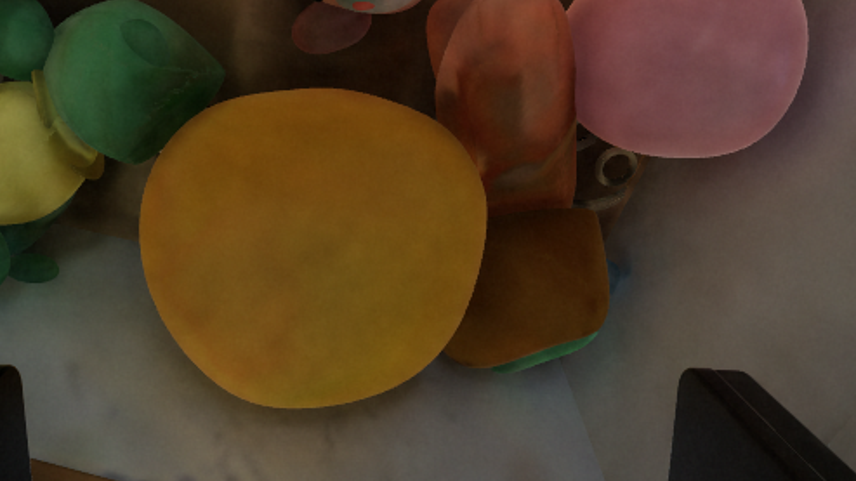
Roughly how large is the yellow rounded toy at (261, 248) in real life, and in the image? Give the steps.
True size ≈ 5.9 cm
Endpoints: (141, 248), (484, 248)
Size in pixels = 484 - 141 = 343 px
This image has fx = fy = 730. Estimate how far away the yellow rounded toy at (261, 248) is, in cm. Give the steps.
Depth = focal length * true size / size in pixels = 730 * 5.9 / 343 = 12.6 cm
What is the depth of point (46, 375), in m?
0.13
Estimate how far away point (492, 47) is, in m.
0.13
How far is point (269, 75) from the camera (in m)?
0.17
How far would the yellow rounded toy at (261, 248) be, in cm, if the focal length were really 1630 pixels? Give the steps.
Depth = focal length * true size / size in pixels = 1630 * 5.9 / 343 = 28.0 cm
